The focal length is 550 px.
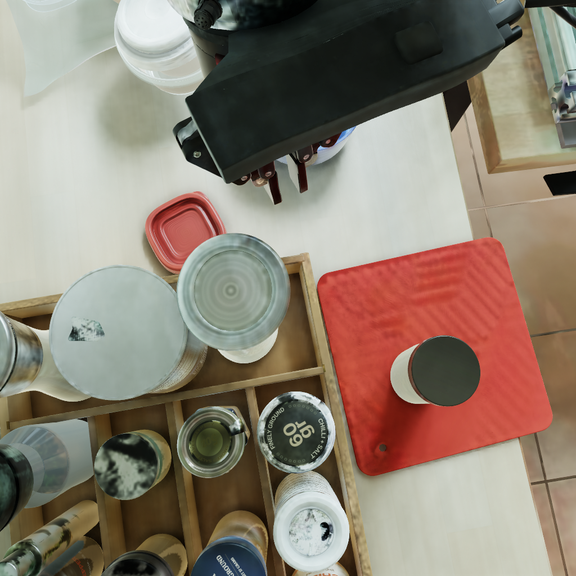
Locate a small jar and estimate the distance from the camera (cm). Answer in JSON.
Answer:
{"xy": [205, 436], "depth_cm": 39.5}

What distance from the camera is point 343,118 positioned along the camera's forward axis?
24.2 cm

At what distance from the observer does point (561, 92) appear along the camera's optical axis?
572 mm

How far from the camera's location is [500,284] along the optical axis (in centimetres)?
50.8

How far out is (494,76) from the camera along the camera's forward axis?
0.607 meters

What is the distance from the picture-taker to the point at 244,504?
1.510ft

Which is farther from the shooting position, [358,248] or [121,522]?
[358,248]

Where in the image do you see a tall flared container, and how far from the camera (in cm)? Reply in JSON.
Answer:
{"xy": [247, 283], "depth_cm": 30.3}

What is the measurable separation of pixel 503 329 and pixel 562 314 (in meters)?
1.065

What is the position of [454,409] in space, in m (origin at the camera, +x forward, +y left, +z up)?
(0.485, -0.147, -0.108)

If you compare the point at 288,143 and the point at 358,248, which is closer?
the point at 288,143

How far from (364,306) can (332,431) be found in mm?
143

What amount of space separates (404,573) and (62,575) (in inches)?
10.65

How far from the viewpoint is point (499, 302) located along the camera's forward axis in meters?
0.505

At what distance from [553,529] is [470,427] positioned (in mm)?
1082

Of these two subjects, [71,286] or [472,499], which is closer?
[71,286]

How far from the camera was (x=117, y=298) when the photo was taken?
13.73 inches

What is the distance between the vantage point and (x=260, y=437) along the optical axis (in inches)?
15.29

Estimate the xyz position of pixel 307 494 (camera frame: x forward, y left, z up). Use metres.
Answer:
(0.362, -0.013, -0.136)
